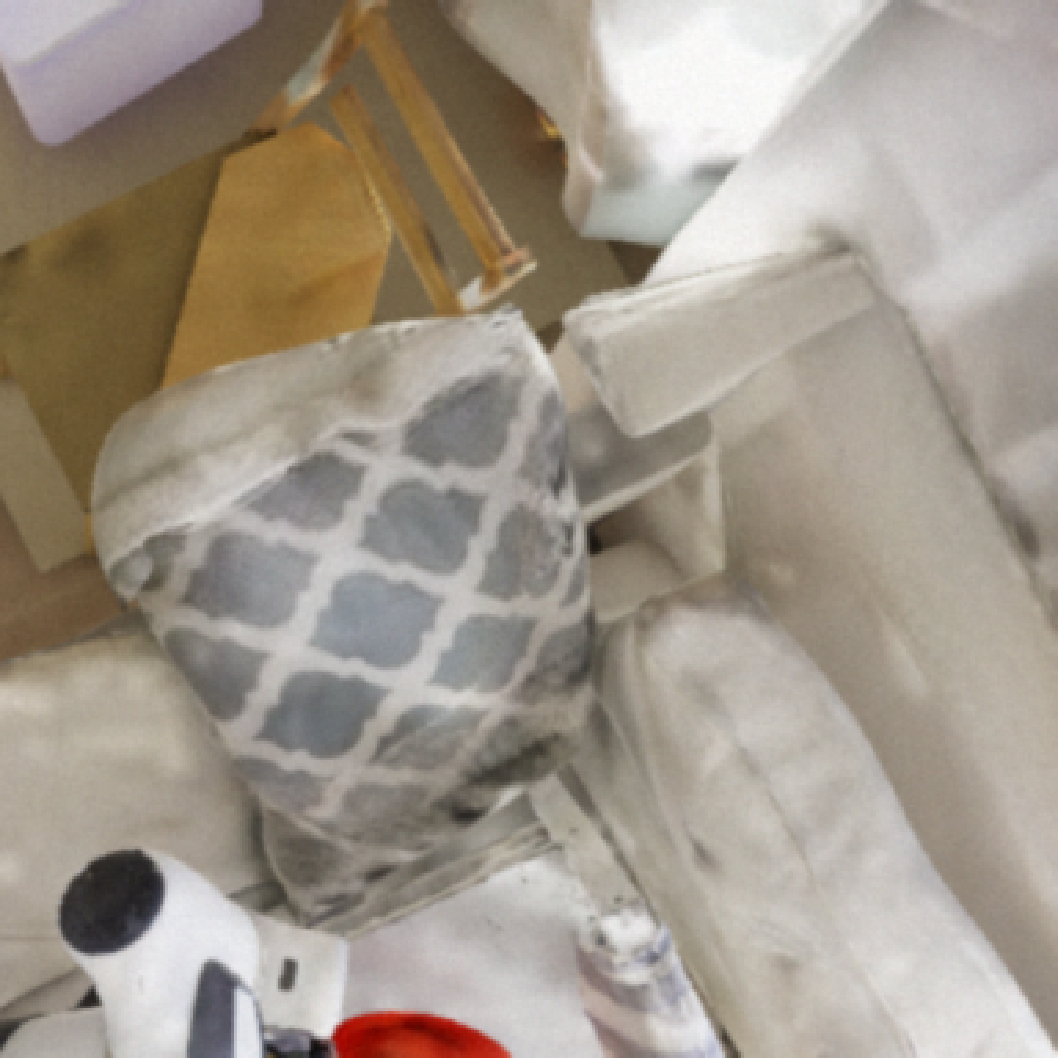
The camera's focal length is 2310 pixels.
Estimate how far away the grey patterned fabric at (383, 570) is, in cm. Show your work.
Real span ≈ 43.0 cm
Endpoints: (265, 355), (510, 801)
Span in pixels = √((510 - 265)² + (801 - 355)²) = 509 px
Depth = focal length · real span / span in pixels = 2310 · 43.0 / 509 = 195.1 cm
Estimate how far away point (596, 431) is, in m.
1.95
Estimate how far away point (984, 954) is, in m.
1.72
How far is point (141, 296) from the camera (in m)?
2.23
